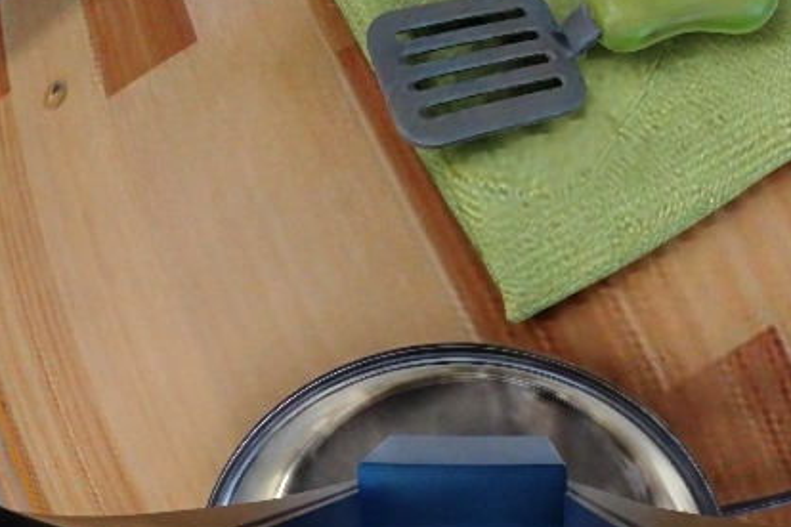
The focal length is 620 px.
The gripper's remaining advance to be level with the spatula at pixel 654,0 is 2.3 inches.
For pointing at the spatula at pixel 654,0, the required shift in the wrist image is up.
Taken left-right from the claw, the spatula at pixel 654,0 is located 1.5 inches to the right.
